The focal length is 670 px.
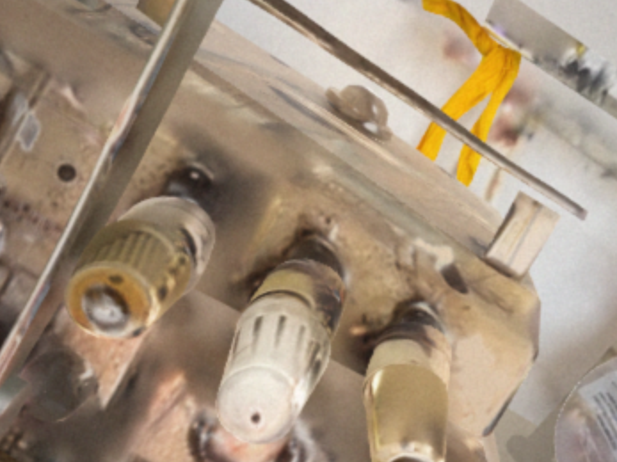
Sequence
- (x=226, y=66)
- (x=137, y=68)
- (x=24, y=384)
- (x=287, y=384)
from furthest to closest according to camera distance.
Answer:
(x=226, y=66)
(x=137, y=68)
(x=24, y=384)
(x=287, y=384)

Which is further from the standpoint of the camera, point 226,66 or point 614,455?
point 614,455

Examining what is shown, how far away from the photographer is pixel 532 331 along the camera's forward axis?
0.535ft

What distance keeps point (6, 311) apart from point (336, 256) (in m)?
0.08

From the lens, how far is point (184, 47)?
0.373ft

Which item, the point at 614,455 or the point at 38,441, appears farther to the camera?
the point at 614,455

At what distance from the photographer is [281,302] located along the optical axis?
13.2 centimetres

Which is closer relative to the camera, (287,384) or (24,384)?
(287,384)

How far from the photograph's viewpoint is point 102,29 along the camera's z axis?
6.20 inches

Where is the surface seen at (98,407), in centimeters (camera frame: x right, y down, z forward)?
(-5.2, 4.4, 16.9)

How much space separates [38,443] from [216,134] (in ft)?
0.30

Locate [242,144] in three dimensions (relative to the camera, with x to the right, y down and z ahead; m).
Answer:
(-0.015, -0.020, 0.153)

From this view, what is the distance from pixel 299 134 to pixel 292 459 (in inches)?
3.22

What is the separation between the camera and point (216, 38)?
208 millimetres

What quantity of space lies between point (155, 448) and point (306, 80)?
128mm

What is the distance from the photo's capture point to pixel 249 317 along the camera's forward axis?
12.9 cm

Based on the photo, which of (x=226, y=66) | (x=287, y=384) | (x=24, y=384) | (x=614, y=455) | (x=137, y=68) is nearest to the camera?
(x=287, y=384)

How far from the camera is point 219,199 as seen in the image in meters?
0.15

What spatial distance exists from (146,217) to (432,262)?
0.07 meters

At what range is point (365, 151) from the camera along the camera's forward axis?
0.19 meters

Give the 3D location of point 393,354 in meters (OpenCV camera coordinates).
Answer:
(0.018, 0.026, 0.141)

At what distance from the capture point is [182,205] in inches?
5.58

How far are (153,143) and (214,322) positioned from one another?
44 mm
